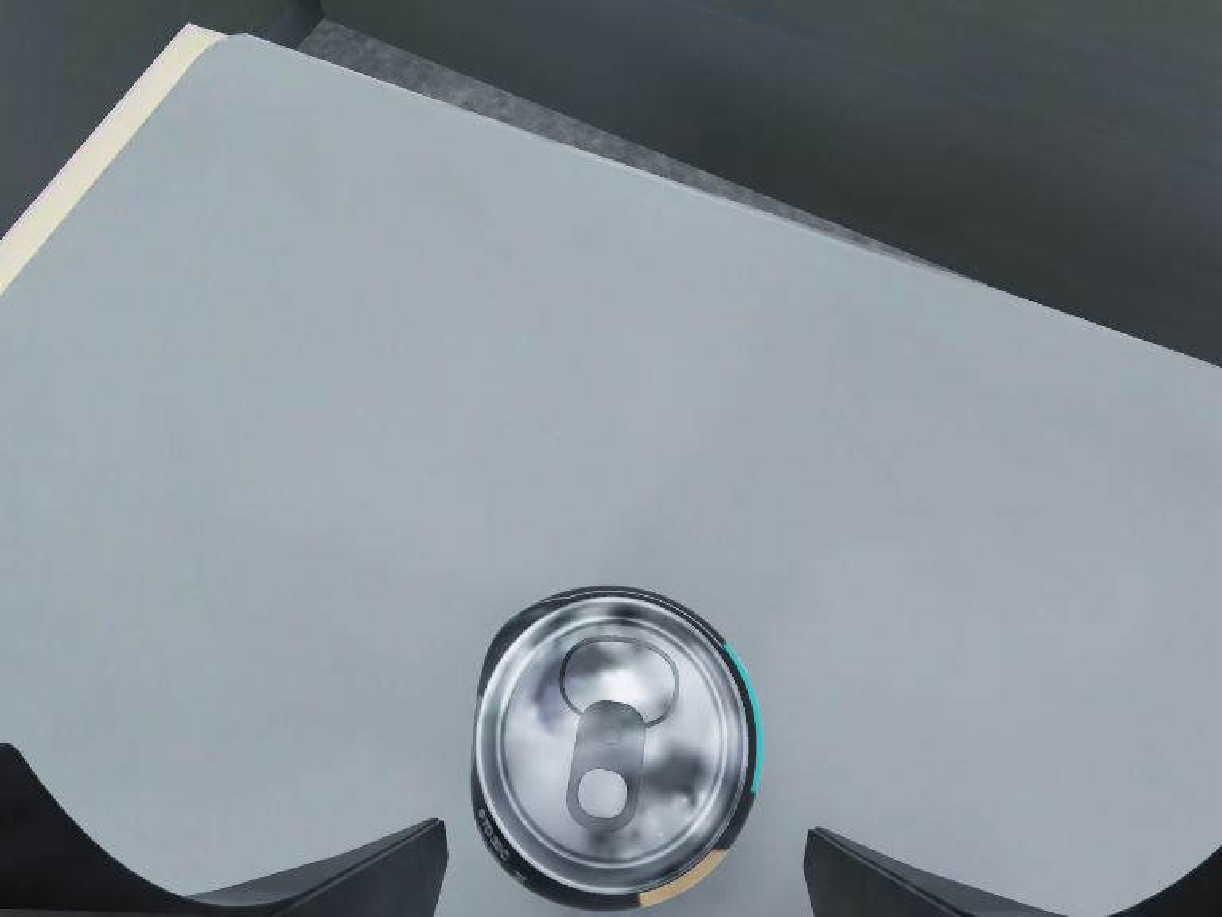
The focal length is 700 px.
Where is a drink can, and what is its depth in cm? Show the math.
Location: (572, 760)
Opposite edges: (470, 749), (762, 749)
Size in pixels = 762 - 470 = 292 px
Real size ≈ 5.9 cm
Distance from the camera = focal length * real size / size in pixels = 700 * 5.9 / 292 = 14.1 cm
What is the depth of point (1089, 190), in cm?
97.3
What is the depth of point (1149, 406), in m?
0.287
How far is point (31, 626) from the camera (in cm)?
26.2
